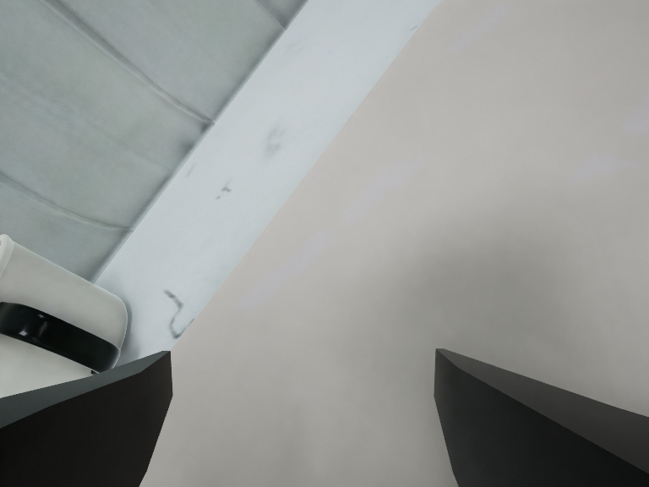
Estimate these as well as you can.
The camera is separated from pixel (546, 174) by 141 millimeters.
Seen from the camera, pixel (513, 112) lies at a depth of 164 millimeters.
Of pixel (56, 315) and pixel (310, 292), the one sitting further away is pixel (56, 315).
The real-world distance between pixel (352, 55) and pixel (546, 174) is approximately 205 millimeters.
Pixel (445, 347) and pixel (310, 292) sit about 63 millimeters from each other.
Pixel (445, 347) has a depth from the camera of 132 millimeters.
Pixel (455, 18) sits 221 millimeters from the camera.
